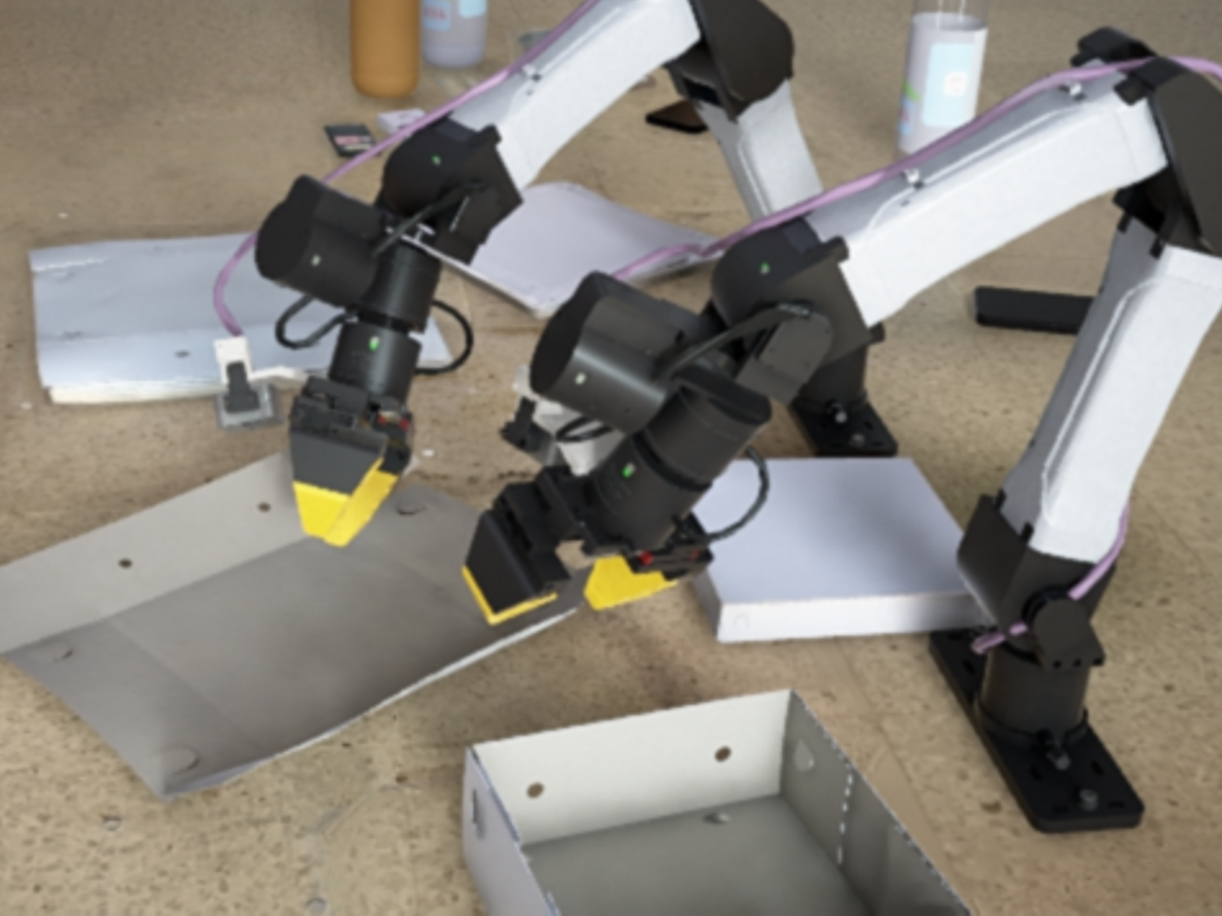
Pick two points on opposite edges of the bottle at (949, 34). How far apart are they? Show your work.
Actual size ~ 8.6 cm
Edge pixels: (908, 28), (984, 39)
Apparent size = sqrt((984 - 908)**2 + (39 - 28)**2) = 77 px
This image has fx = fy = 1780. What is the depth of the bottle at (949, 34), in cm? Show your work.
Distance = focal length * actual size / apparent size = 1780 * 8.6 / 77 = 198.8 cm
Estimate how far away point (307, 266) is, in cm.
112.4
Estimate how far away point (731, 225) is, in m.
1.942
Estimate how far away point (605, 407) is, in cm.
94.3
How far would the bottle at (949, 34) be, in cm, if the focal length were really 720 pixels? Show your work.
Distance = focal length * actual size / apparent size = 720 * 8.6 / 77 = 80.4 cm
